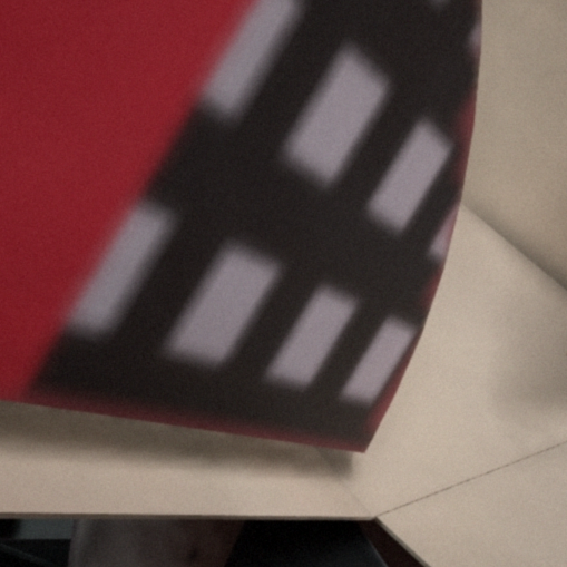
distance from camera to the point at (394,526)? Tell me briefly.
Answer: From where the picture was taken, the point at (394,526) is about 84 millimetres away.
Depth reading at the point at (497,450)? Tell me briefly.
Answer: From the lens, the point at (497,450) is about 103 millimetres away.
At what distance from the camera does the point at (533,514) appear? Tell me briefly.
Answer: The point at (533,514) is at a depth of 95 millimetres.
